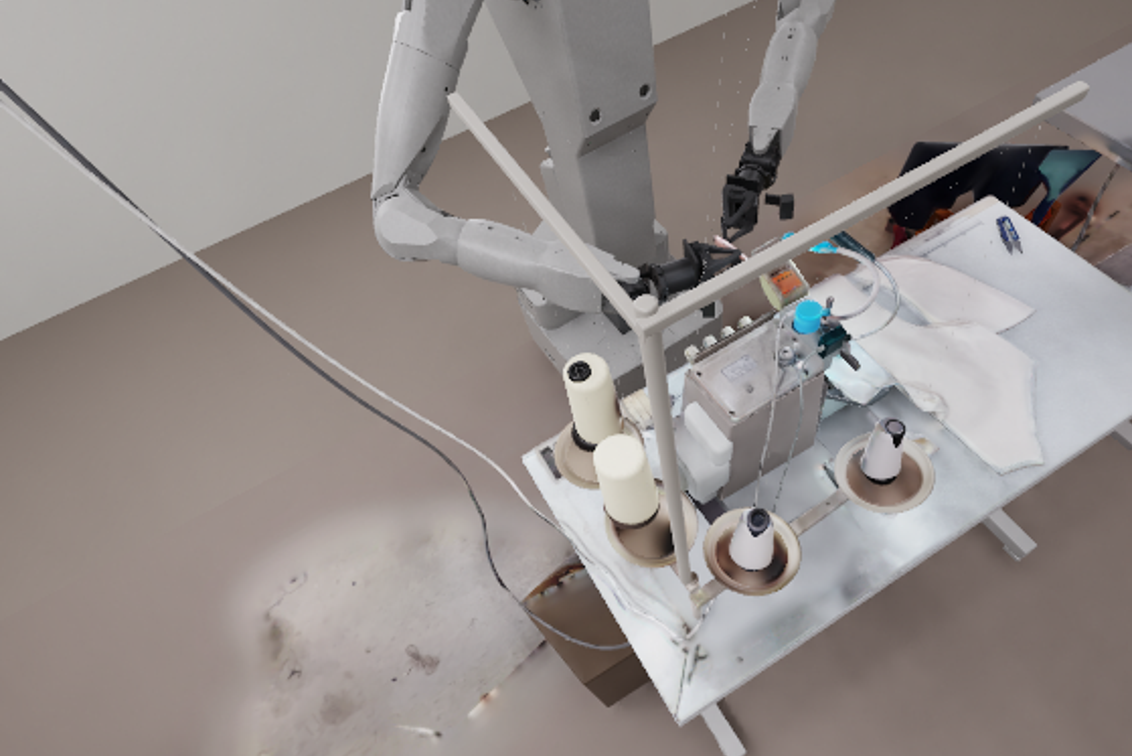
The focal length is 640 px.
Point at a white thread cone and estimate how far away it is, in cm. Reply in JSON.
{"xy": [881, 469], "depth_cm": 85.3}
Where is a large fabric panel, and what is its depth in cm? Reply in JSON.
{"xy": [987, 406], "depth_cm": 109.7}
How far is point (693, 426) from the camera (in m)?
0.959
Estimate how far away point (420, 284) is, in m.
2.476
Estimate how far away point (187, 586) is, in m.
1.944
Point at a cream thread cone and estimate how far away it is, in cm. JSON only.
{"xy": [632, 491], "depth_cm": 74.8}
